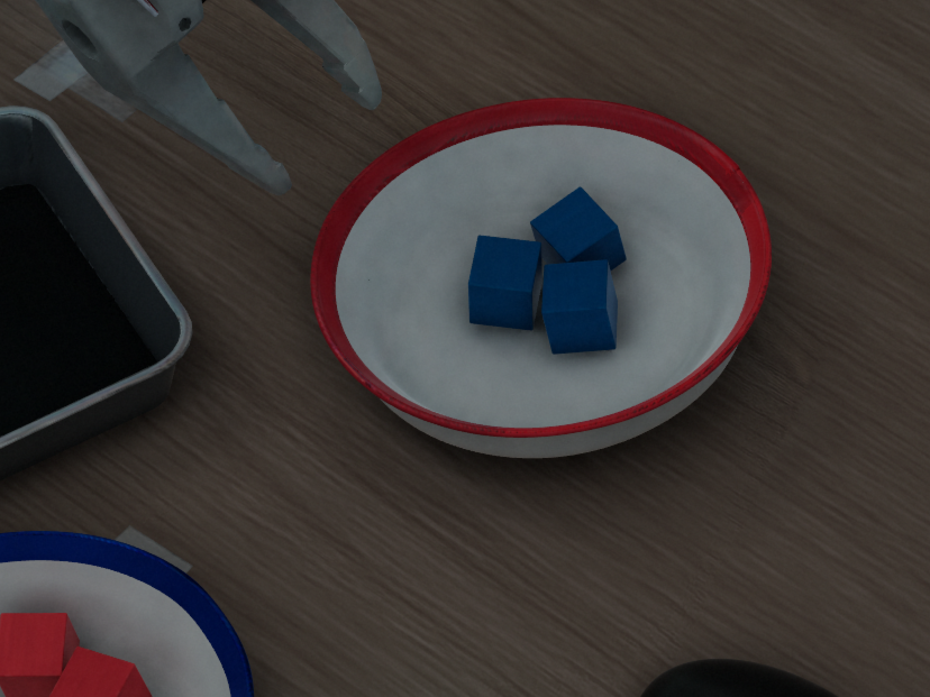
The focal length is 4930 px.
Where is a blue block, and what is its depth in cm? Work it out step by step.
Location: (513, 263)
Edge pixels: (500, 326), (510, 239)
Apparent span = √((510 - 500)² + (326 - 239)²) = 88 px
Actual span ≈ 2.8 cm
Distance = focal length · actual span / apparent span = 4930 · 2.8 / 88 = 156.9 cm
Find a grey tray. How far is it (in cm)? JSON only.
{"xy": [146, 299], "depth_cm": 156.0}
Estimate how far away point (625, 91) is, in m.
1.623
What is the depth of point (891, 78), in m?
1.612
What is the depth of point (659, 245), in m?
1.560
